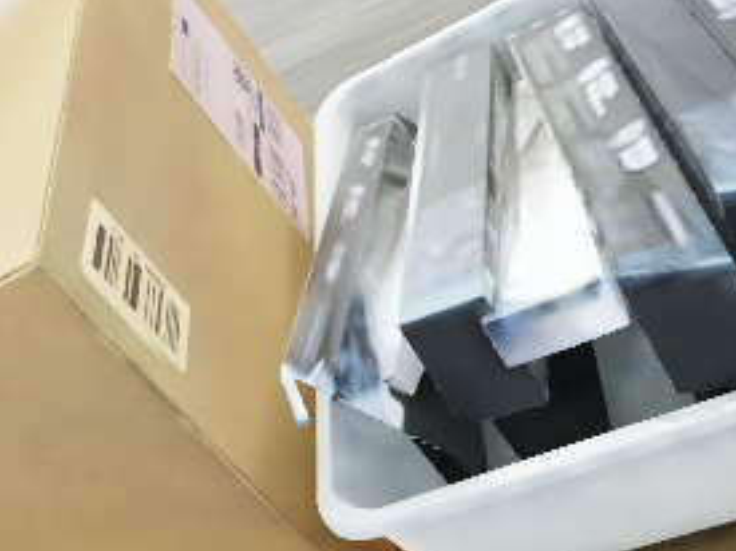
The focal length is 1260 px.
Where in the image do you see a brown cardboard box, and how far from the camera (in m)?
(111, 175), 0.573 m

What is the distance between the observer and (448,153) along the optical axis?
62.5 centimetres

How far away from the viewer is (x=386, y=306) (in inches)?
22.75

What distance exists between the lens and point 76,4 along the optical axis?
24.71 inches

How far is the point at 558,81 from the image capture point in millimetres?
655

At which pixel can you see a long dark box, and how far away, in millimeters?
(638, 220), 504 millimeters

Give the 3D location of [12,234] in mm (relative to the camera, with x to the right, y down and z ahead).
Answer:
(-144, -18, 501)

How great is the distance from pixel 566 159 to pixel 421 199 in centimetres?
6.5

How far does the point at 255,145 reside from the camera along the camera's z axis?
778 mm

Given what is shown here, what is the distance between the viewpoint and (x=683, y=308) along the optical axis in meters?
0.47

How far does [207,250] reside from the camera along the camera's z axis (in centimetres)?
64.0

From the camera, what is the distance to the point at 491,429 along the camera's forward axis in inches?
26.06

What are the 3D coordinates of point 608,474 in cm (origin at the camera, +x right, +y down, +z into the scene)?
(9.3, 8.0, 52.5)
